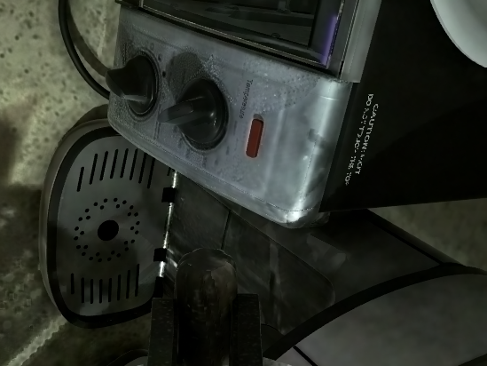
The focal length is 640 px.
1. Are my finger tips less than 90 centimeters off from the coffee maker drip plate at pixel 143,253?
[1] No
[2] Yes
2
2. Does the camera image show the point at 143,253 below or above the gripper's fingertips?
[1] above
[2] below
1
